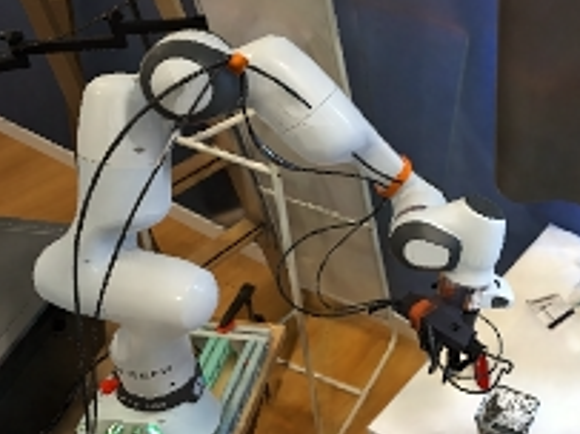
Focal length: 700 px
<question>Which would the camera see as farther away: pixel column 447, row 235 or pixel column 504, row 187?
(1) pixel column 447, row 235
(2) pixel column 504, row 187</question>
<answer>2</answer>
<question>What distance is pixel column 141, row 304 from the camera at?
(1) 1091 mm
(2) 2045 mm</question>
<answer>1</answer>
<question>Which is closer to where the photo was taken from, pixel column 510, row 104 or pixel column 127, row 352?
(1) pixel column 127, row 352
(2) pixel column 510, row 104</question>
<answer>1</answer>
